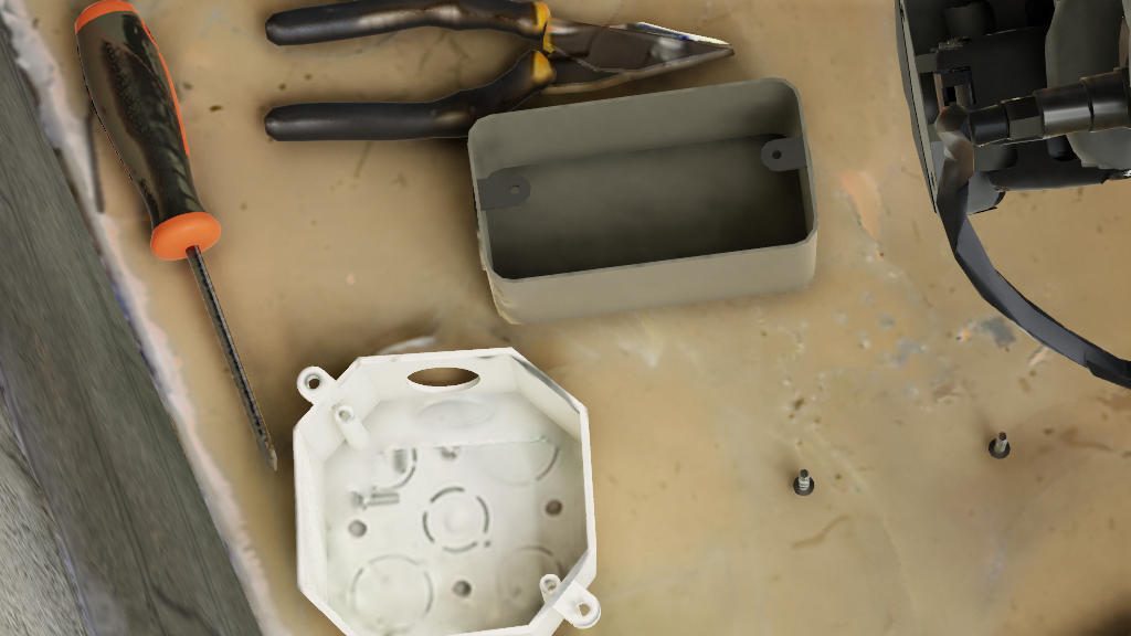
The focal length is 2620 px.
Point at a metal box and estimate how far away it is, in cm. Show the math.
Pixel: (714, 154)
Opposite edges: (476, 223), (815, 179)
Size in pixels = √((815 − 476)² + (223 − 179)²) = 342 px
Physical size ≈ 11.0 cm
Distance from the camera = focal length × physical size / size in pixels = 2620 × 11.0 / 342 = 84.3 cm
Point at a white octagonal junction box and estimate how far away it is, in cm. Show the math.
Pixel: (484, 464)
Opposite edges: (295, 502), (593, 488)
Size in pixels = √((593 − 295)² + (502 − 488)²) = 298 px
Physical size ≈ 9.4 cm
Distance from the camera = focal length × physical size / size in pixels = 2620 × 9.4 / 298 = 82.6 cm
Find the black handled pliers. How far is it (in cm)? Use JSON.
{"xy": [587, 62], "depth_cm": 85.7}
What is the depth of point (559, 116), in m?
0.82
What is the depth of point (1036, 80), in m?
0.56
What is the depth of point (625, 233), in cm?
84.2
